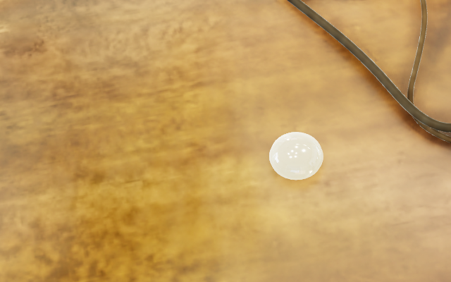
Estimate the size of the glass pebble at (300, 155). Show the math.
Real size: about 2.2 cm
Opposite edges: (269, 155), (323, 155)
Apparent size = 323 - 269 = 54 px
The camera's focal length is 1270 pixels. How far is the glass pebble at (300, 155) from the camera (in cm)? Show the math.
Depth = focal length * real size / apparent size = 1270 * 2.2 / 54 = 51.7 cm
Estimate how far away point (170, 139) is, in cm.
52.3
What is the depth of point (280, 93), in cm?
53.6
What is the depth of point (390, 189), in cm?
50.5
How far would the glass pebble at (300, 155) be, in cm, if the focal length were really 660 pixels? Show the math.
Depth = focal length * real size / apparent size = 660 * 2.2 / 54 = 26.9 cm
